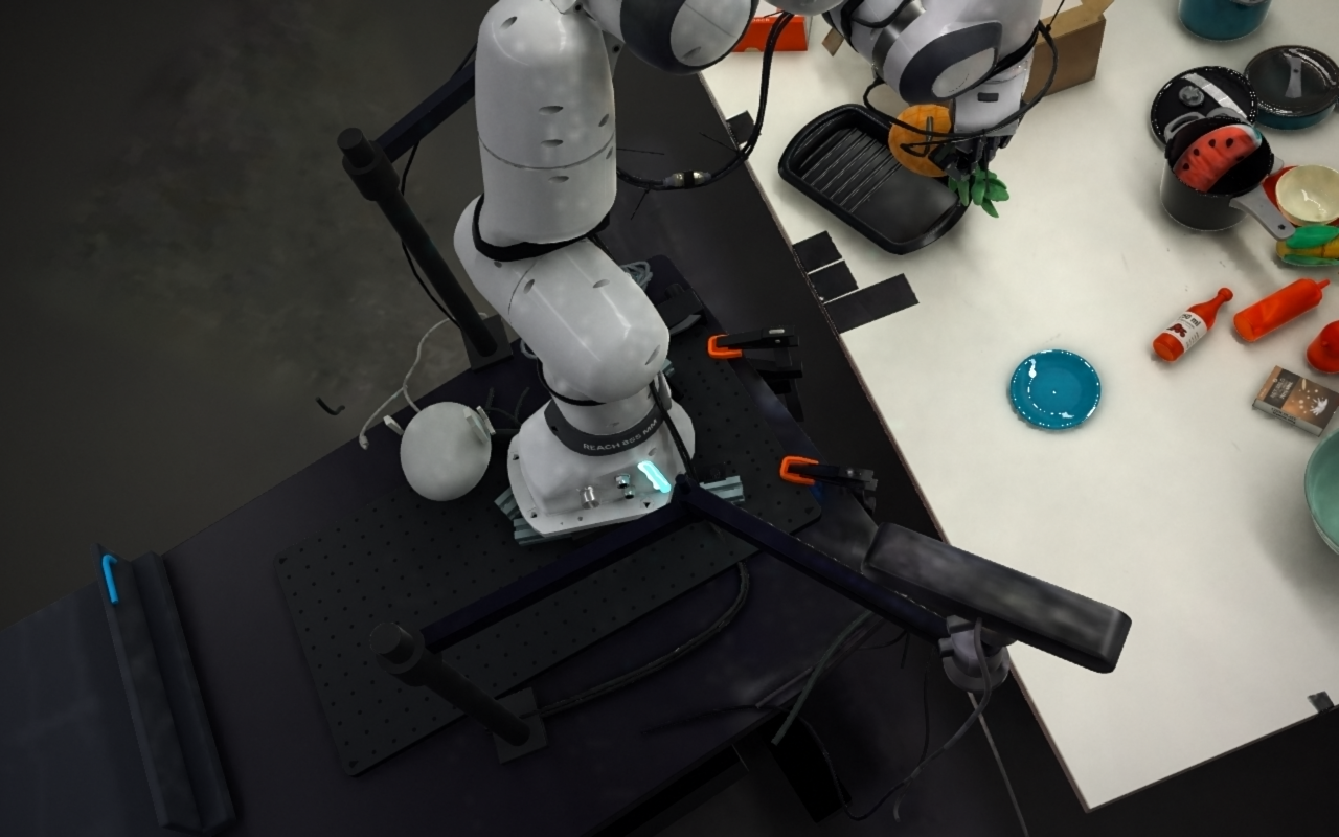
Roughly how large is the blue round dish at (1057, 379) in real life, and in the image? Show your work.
Real span ≈ 9.9 cm
Edge pixels: (1010, 382), (1100, 397)
Span in pixels = √((1100 − 1010)² + (397 − 382)²) = 91 px
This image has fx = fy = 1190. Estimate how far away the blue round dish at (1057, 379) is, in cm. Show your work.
Distance from the camera = focal length × real span / span in pixels = 1190 × 9.9 / 91 = 129.5 cm
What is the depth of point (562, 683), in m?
1.335
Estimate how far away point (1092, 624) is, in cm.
75.4
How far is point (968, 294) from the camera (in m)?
1.462
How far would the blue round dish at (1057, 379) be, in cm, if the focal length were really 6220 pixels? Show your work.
Distance from the camera = focal length × real span / span in pixels = 6220 × 9.9 / 91 = 676.7 cm
